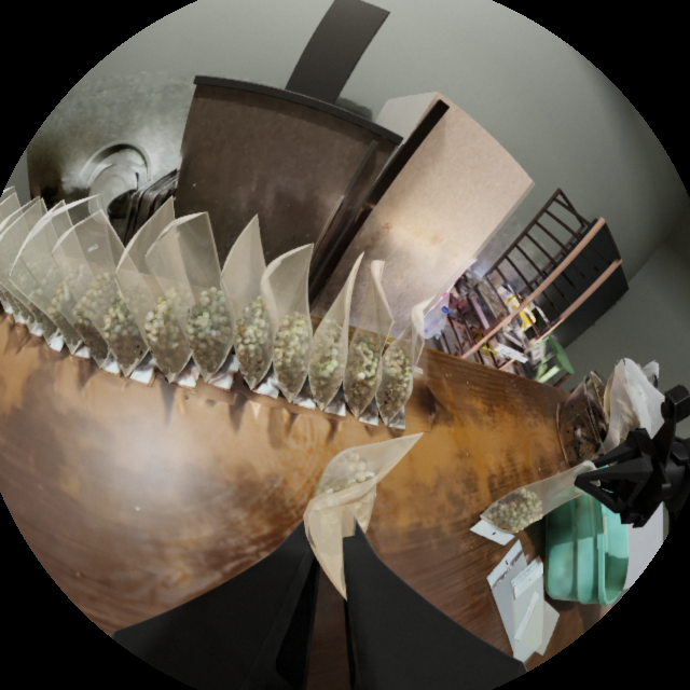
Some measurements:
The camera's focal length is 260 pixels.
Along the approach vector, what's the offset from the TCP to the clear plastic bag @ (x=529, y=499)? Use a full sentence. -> The fingertips would come level with the clear plastic bag @ (x=529, y=499) after a forward move of 10.1 centimetres.
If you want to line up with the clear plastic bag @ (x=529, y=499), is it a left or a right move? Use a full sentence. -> For alignment with the clear plastic bag @ (x=529, y=499), the direction of travel is right.
